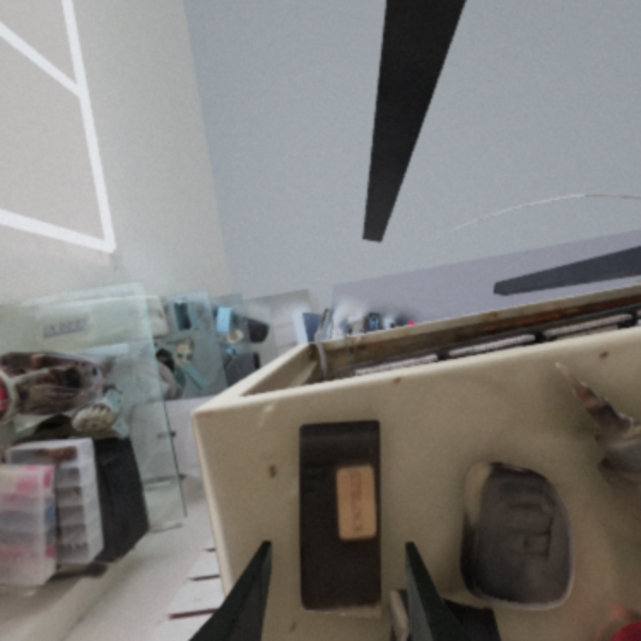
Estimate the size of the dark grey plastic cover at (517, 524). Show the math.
Physical size ≈ 5.6 cm
Edge pixels: (517, 464), (517, 608)
Size in the image = 608 - 464 = 144 px
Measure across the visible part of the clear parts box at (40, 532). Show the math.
Physical size ≈ 25.0 cm
Edge pixels: (36, 441), (43, 584)
Size in the image = sqrt((43 - 36)^2 + (584 - 441)^2) = 143 px
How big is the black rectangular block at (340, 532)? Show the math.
Physical size ≈ 7.9 cm
Edge pixels: (340, 422), (340, 613)
Size in the image = 613 - 422 = 191 px
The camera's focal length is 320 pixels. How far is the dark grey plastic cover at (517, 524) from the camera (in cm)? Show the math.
Distance from the camera = focal length * physical size / size in the image = 320 * 5.6 / 144 = 12.4 cm
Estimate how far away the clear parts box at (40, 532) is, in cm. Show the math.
Distance from the camera = focal length * physical size / size in the image = 320 * 25.0 / 143 = 55.9 cm
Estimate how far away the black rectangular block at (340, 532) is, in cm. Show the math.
Distance from the camera = focal length * physical size / size in the image = 320 * 7.9 / 191 = 13.2 cm
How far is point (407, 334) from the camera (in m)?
0.375
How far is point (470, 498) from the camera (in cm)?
12.4
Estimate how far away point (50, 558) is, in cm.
57.7
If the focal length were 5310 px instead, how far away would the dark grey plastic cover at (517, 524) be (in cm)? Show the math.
Distance from the camera = focal length * physical size / size in the image = 5310 * 5.6 / 144 = 206.5 cm
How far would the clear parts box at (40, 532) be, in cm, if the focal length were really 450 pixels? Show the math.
Distance from the camera = focal length * physical size / size in the image = 450 * 25.0 / 143 = 78.7 cm
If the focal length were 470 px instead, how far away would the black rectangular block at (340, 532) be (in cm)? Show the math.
Distance from the camera = focal length * physical size / size in the image = 470 * 7.9 / 191 = 19.4 cm
